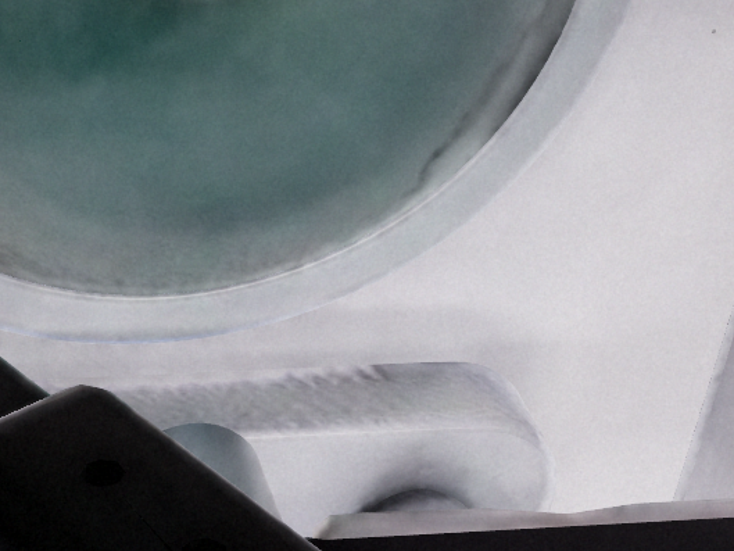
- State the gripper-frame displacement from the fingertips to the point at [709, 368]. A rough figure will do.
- right 10 cm, down 12 cm and forward 13 cm
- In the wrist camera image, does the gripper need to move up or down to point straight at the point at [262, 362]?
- down
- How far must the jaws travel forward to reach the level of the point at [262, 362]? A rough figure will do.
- 12 cm
